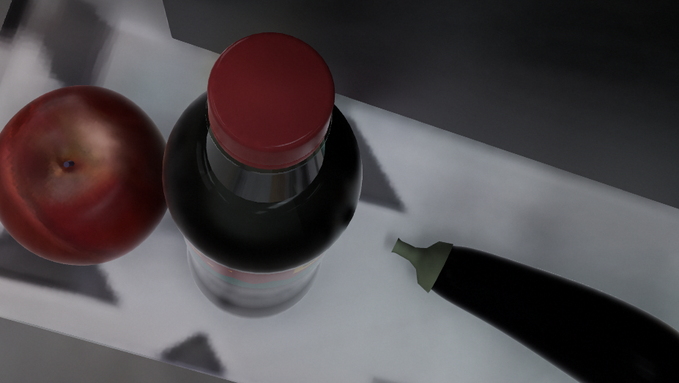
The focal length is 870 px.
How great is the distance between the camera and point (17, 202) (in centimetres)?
37.3

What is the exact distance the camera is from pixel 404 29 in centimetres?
34.8

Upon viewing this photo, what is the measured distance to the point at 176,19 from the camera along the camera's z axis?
0.417 meters

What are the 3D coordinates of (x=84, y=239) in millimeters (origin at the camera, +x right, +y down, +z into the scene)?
(-111, 21, 377)

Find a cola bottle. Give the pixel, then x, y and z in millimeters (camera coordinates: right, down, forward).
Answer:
(222,210), at (-34, 6, 251)

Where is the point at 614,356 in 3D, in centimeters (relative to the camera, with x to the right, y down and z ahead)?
(12.8, 7.6, 40.5)

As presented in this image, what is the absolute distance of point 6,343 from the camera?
45.79 inches

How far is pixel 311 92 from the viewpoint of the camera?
0.681 ft

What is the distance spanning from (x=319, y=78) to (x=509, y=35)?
5.44 inches

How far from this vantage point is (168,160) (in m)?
0.265

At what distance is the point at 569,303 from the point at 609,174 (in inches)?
2.73

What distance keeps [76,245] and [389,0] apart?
0.172 m

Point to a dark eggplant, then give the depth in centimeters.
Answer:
(606, 343), 40.6 centimeters

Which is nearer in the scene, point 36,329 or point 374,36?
point 374,36

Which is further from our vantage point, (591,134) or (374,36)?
(591,134)

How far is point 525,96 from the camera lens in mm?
374

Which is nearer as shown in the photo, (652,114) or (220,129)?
(220,129)

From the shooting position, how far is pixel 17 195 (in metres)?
0.372

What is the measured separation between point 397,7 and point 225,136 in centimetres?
14.7

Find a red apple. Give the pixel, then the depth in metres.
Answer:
(58, 188), 0.374 metres
